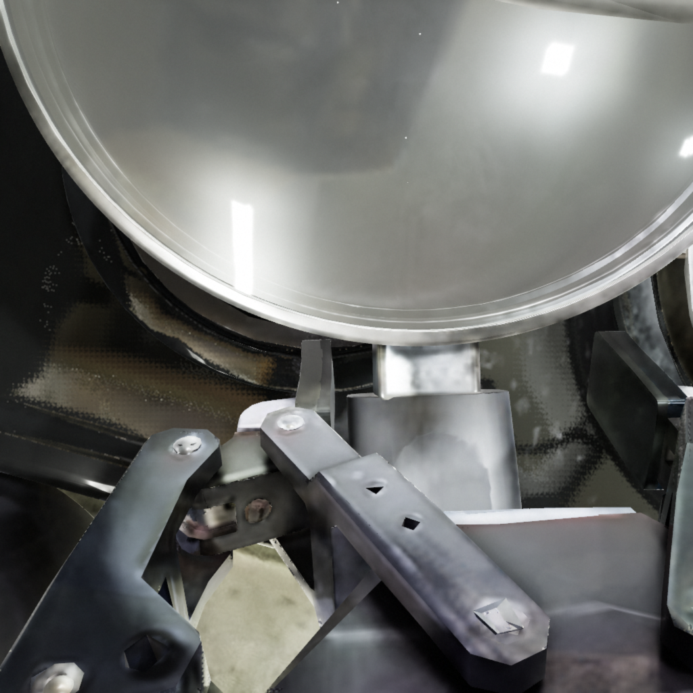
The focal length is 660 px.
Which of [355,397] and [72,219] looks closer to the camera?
[355,397]

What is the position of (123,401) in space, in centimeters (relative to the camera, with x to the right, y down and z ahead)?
(-8.1, 2.0, 24.1)

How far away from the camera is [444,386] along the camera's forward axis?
0.522ft

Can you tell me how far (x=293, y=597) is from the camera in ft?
0.96

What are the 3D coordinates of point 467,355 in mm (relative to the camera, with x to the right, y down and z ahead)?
(30, 2, 162)

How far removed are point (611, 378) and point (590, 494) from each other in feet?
0.36

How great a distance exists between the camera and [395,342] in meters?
0.14

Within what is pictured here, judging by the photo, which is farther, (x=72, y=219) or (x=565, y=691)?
(x=72, y=219)

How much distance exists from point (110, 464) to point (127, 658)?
0.542 feet

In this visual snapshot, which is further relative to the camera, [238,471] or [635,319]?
[635,319]

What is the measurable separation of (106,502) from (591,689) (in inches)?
2.80

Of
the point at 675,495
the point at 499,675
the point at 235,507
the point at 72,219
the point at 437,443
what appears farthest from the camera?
the point at 72,219

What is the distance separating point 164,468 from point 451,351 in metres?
0.08

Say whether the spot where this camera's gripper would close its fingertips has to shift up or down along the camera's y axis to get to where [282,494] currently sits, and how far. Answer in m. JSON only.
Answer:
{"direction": "down", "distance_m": 0.023}

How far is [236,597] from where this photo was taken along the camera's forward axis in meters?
0.29

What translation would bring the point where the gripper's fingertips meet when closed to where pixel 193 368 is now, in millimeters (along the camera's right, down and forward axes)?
(-84, 5, 69)

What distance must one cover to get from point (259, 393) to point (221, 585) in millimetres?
104

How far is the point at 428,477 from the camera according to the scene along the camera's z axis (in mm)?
152

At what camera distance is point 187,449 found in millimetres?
114

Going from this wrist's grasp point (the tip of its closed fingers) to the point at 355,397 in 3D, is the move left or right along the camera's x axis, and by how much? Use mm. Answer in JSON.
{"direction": "left", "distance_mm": 26}

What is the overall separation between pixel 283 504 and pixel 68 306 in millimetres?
156

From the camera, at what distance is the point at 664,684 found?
73mm

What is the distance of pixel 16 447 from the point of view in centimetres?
23.1

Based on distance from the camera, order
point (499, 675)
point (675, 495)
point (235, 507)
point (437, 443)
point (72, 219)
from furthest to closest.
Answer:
point (72, 219)
point (437, 443)
point (235, 507)
point (675, 495)
point (499, 675)

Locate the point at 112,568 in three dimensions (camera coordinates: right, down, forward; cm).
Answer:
(-3.1, 3.0, 8.8)

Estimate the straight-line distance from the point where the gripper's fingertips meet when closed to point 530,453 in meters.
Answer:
0.09

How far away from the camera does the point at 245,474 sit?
117 mm
